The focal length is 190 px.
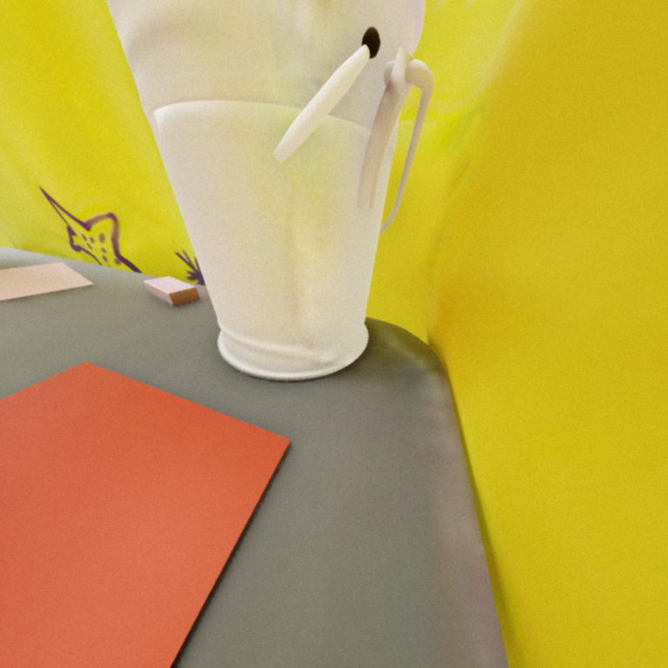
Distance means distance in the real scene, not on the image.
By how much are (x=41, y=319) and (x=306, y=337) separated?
179 mm

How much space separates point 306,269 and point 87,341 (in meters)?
0.136

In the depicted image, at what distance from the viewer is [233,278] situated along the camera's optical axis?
0.070 m

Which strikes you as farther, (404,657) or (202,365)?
(202,365)

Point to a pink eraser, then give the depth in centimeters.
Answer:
[177, 290], 14.7 centimeters

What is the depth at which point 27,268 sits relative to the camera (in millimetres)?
199

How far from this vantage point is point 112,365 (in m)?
0.093

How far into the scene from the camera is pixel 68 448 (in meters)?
0.060

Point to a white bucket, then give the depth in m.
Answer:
[272, 188], 0.053 m

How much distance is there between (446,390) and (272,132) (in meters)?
0.110

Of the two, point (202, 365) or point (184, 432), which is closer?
point (184, 432)

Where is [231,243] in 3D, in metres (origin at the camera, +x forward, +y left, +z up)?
(0.063, 0.033, 0.029)

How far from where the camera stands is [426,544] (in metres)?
0.048

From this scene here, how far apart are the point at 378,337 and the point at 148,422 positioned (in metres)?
0.114

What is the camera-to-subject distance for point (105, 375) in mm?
86

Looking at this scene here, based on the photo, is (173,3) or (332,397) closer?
(173,3)

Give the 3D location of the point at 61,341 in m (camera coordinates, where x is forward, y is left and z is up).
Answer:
(0.107, 0.149, -0.004)

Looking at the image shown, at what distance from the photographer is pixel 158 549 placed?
0.044 metres

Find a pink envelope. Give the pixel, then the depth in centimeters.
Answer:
(67, 280), 17.7 centimeters

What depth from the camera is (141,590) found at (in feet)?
0.128
